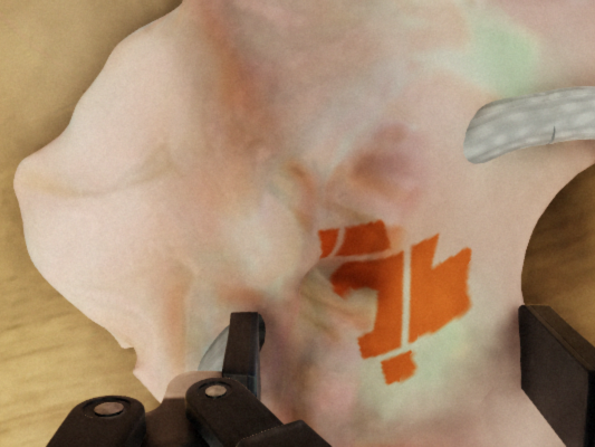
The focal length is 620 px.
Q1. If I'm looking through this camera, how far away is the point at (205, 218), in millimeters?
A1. The camera is 154 mm from the point at (205, 218).

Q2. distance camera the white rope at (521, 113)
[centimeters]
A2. Approximately 13.9 cm.

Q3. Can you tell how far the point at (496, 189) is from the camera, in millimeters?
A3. Roughly 148 mm from the viewpoint.

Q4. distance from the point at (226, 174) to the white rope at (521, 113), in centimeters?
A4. Approximately 6.9 cm.

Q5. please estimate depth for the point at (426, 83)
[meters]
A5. It's about 0.133 m away.

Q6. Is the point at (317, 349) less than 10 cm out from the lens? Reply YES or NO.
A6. NO

